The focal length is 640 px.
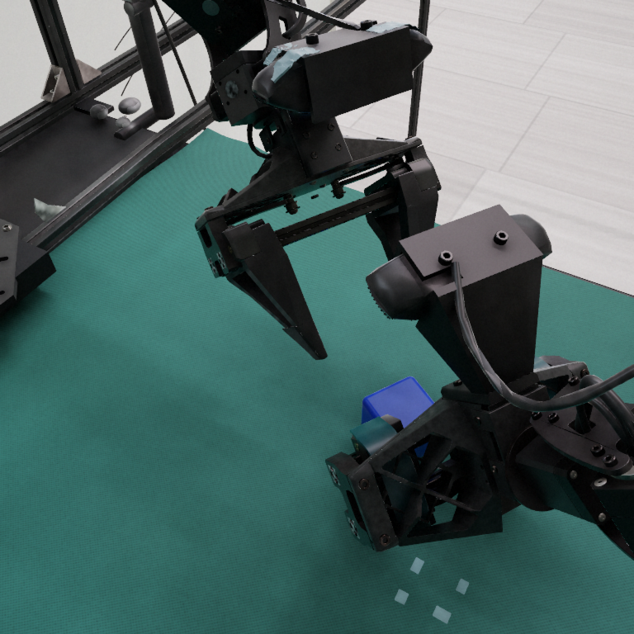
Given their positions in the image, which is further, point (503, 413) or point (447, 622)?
point (447, 622)

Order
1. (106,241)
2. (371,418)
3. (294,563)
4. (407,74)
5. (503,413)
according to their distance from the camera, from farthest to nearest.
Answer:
1. (106,241)
2. (371,418)
3. (294,563)
4. (407,74)
5. (503,413)

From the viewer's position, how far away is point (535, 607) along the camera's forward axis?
0.363 metres

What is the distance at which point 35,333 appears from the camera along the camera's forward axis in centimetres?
51.3

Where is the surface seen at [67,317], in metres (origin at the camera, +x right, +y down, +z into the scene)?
(-0.205, 0.000, 0.523)

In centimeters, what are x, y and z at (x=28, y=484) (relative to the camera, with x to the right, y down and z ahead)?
(-19.1, 11.1, 42.2)

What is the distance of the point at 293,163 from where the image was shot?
36.6cm

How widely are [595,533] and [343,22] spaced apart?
0.328m

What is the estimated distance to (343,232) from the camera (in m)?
0.587

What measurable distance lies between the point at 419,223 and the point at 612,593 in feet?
0.801

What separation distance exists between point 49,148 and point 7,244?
21.3 cm

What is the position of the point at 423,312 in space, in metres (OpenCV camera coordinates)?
(0.047, -0.002, 0.278)

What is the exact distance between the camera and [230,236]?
0.358 metres

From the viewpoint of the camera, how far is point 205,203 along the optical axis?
621 millimetres

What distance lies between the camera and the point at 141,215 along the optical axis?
0.611m

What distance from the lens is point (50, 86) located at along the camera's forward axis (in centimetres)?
72.7

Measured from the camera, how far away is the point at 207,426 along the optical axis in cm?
45.0

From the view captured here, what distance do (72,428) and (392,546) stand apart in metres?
0.255

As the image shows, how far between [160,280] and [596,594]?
397 mm

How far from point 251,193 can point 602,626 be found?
31.2 cm

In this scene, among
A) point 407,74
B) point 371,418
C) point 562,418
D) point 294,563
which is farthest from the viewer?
point 371,418

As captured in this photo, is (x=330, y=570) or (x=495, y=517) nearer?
(x=495, y=517)
